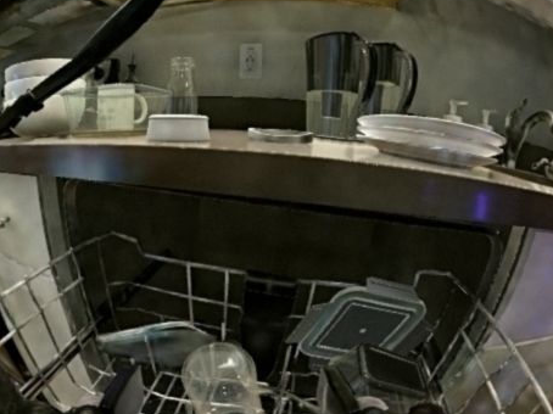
Is pixel 495,31 nearer than 0.44 m to the camera or not? Answer: No
Based on this photo, what's the distance between the pitcher at 338,99 and pixel 224,40? Round it. Answer: 0.44 m
The pitcher at 338,99 or the plate at 433,154, which one's closer? Answer: The plate
Estimate the camera's range to the clear glass at 236,401. Round it. Answer: 0.18 m
Is pixel 223,101 less than 1.4 m away from where the picture was taken? Answer: Yes
